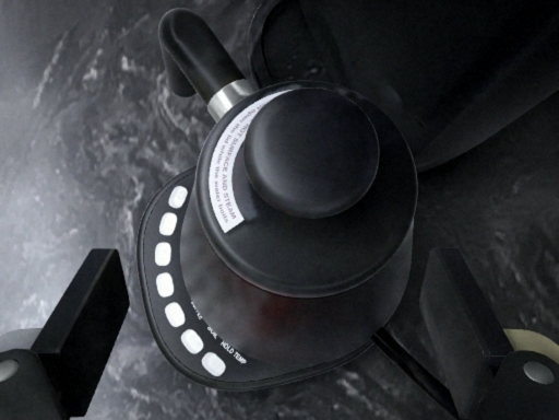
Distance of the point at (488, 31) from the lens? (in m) Approximately 0.158 m.
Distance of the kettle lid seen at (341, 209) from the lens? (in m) Approximately 0.115 m.
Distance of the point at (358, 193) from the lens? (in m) Approximately 0.115 m.
